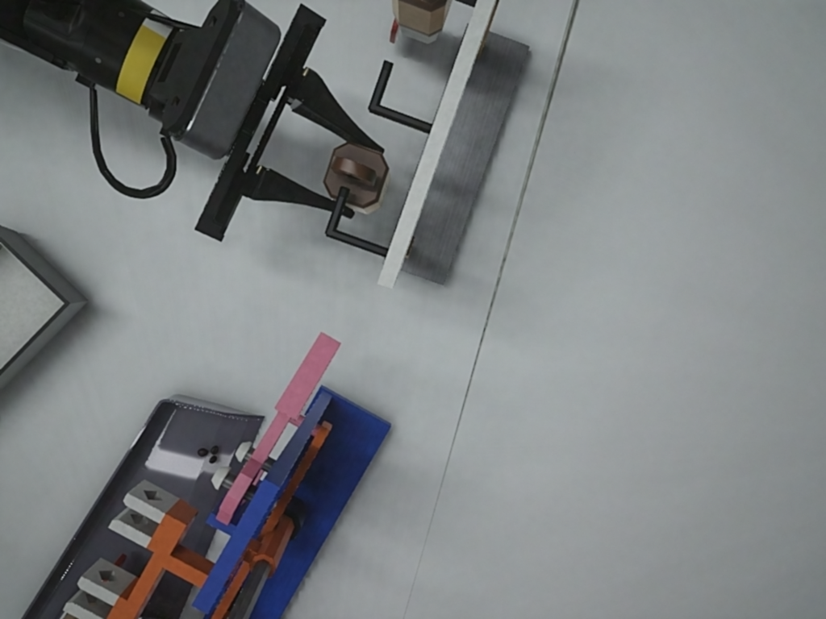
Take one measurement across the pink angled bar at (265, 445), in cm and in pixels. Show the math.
Real span ≈ 12.1 cm
Opposite edges: (220, 521), (331, 337)
Apparent span = √((331 − 220)² + (521 − 337)²) = 215 px
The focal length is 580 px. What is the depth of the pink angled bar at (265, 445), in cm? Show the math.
Depth = focal length × real span ÷ apparent span = 580 × 12.1 ÷ 215 = 32.6 cm
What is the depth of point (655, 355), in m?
0.536
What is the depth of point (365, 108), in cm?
51.7
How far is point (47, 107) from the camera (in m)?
0.514
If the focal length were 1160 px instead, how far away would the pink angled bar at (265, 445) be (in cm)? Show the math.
Depth = focal length × real span ÷ apparent span = 1160 × 12.1 ÷ 215 = 65.3 cm
